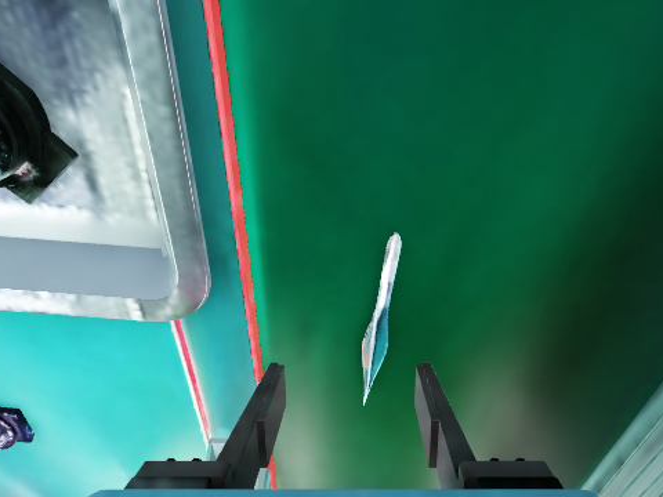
> What depth would a depth sensor at the camera report for pixel (181, 291)?
16.4cm
> The tweezers near (375, 358) is less than 33cm from camera, true? (yes/no)
yes
> How far into the scene is pixel (170, 119), counting from the camera?
12.5cm
> Tell me the distance between pixel (181, 291) and pixel (622, 460).
31.5cm
